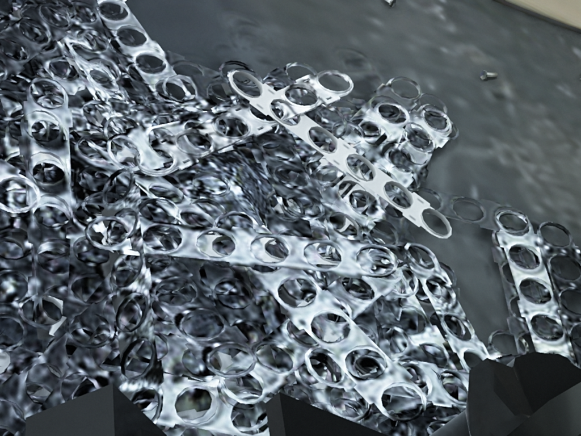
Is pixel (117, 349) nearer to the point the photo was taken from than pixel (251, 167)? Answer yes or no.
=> yes
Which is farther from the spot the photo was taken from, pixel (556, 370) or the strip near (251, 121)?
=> The strip near (251, 121) is more distant.
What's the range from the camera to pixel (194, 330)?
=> It's about 476mm away.
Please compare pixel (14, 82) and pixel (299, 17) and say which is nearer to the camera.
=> Pixel (14, 82), it seems.
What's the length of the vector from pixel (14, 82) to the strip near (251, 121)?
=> Roughly 99mm in a straight line.
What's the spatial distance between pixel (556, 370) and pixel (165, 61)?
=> ~339mm
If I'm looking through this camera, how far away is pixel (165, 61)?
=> About 605mm from the camera.
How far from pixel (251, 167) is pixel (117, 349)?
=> It comes to 132mm.
